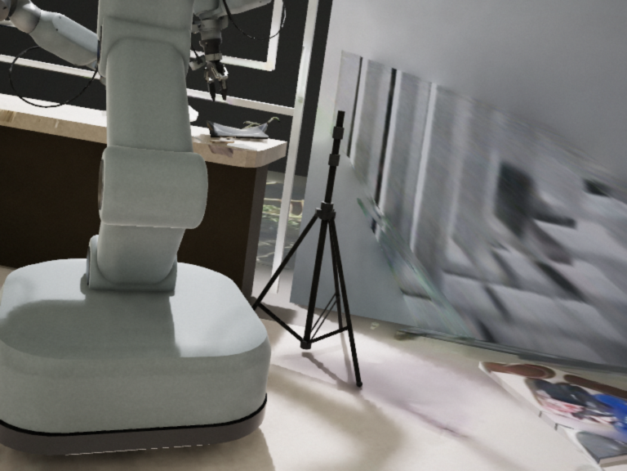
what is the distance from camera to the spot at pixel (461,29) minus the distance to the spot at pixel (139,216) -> 0.8 metres
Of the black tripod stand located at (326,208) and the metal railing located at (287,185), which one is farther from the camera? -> the metal railing
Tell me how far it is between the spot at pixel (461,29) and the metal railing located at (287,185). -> 0.8 metres
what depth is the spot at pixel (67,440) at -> 1.3 metres
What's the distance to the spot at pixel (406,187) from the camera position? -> 2.3 metres
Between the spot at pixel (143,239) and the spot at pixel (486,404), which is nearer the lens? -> the spot at pixel (143,239)
